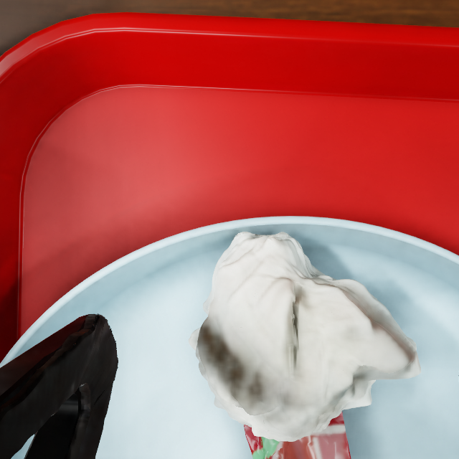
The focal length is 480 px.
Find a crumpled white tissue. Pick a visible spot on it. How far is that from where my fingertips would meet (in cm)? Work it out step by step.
Where the fingertips would meet: at (286, 348), depth ≈ 9.7 cm
Crumpled white tissue: at (297, 363), depth ≈ 10.8 cm
Ahead = object depth - fingertip depth = 10.8 - 9.7 = 1.1 cm
Right of the fingertips ≈ 0.3 cm
Down from the fingertips ≈ 0.6 cm
Total distance = √(ahead² + right² + down²) = √(1.1² + 0.3² + 0.6²) = 1.3 cm
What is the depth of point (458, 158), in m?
0.14
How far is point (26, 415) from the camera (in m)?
0.07
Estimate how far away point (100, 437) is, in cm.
9.2
